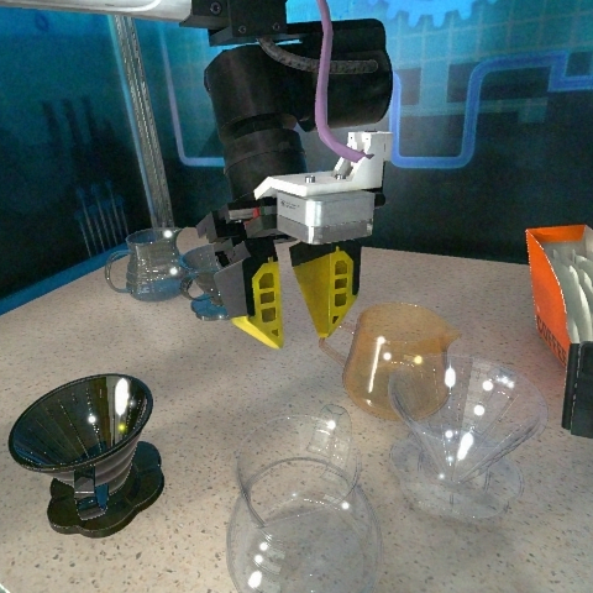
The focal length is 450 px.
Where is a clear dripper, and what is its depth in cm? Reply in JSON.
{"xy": [470, 440], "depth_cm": 35.8}
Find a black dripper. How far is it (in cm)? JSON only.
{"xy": [84, 451], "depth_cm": 37.9}
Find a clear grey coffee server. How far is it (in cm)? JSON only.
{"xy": [162, 279], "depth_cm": 68.0}
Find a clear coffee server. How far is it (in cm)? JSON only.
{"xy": [304, 462], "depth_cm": 32.8}
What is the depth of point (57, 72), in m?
0.816
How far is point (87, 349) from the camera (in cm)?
59.4
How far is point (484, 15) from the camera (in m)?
0.613
